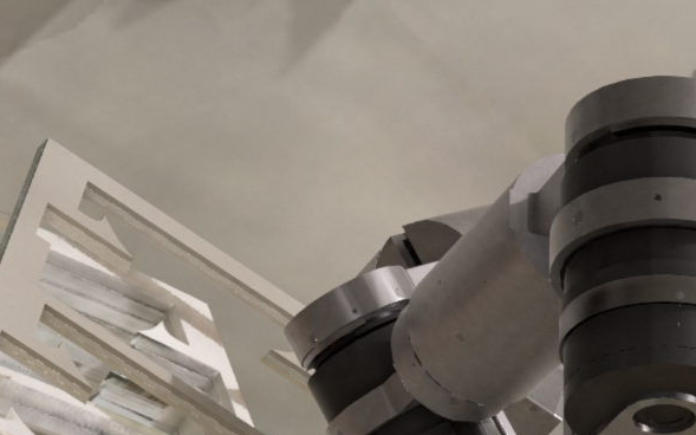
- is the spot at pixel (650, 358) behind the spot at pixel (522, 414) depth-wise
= No.
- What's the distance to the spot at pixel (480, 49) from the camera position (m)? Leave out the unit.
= 2.96
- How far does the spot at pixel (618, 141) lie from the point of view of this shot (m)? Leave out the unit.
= 1.98
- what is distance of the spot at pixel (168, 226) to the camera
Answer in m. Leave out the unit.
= 2.77
